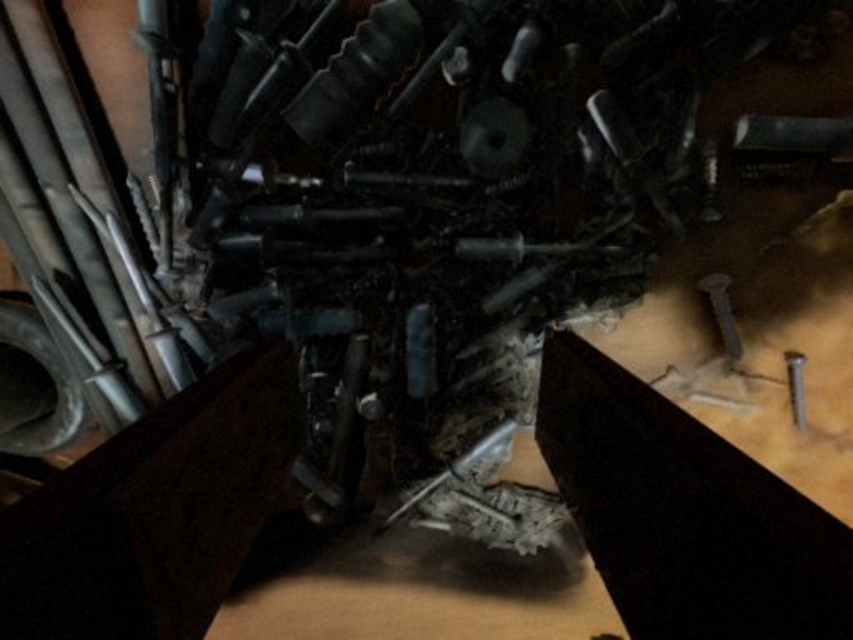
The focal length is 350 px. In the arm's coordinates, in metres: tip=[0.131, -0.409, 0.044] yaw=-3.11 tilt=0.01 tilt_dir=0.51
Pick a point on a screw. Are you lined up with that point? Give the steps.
Screw: pixel (708, 214)
Where the gripper would land: (421, 348)
Gap right in the image ≈ 0.075 m
Gap up in the image ≈ 0.032 m
Image right, in the arm's axes = (cos(yaw), sin(yaw)) = (cos(-3.11), sin(-3.11)) = (-1.000, -0.032)
Image up, in the arm's axes = (-sin(yaw), cos(yaw)) = (0.032, -1.000)
Move = gap right * image right + gap up * image up = 0.075 * (-1.000, -0.032) + 0.032 * (0.032, -1.000) = (-0.074, -0.034) m
Goal = tip + move = (0.131, -0.409) + (-0.074, -0.034) = (0.057, -0.443) m
Distance to move = sqrt((-0.074)^2 + (-0.034)^2) = 0.081 m
Lined up (within 0.02 m)? 0.081 >= 0.02, so no
